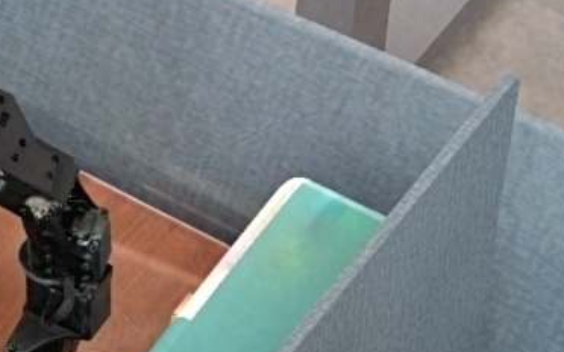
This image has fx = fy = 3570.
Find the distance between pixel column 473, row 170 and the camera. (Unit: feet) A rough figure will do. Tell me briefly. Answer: Pixel column 473, row 170 sits 7 feet from the camera.
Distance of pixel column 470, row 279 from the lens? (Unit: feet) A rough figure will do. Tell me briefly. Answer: The scene depth at pixel column 470, row 279 is 7 feet.
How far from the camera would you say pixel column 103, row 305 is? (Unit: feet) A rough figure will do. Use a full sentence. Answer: The estimated depth of pixel column 103, row 305 from the camera is 7 feet.
